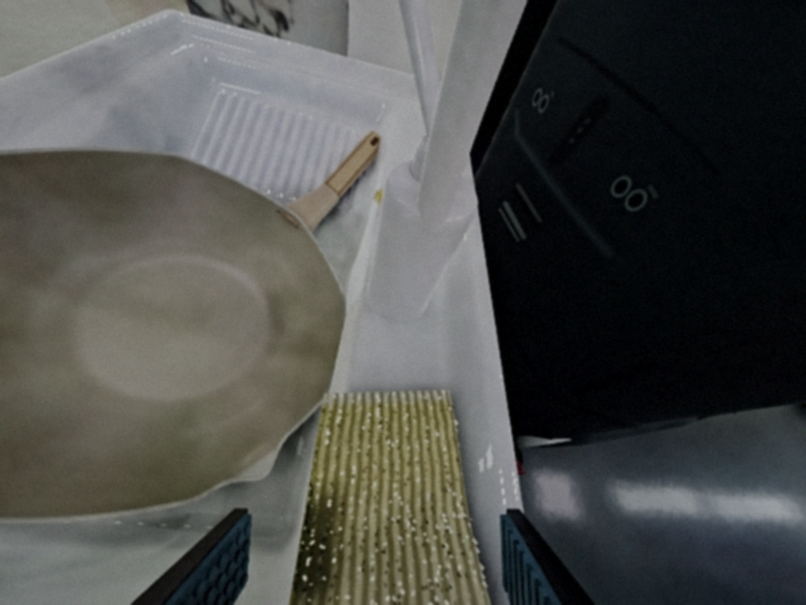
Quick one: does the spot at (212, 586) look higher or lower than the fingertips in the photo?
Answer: Lower
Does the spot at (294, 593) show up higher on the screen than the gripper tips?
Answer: No
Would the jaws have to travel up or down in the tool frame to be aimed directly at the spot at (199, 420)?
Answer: Down
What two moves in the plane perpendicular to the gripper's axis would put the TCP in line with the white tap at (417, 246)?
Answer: 1.7 centimetres to the right; 12.0 centimetres up
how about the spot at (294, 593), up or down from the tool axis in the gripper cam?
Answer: Down
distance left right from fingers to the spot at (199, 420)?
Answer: 20.0 centimetres to the left
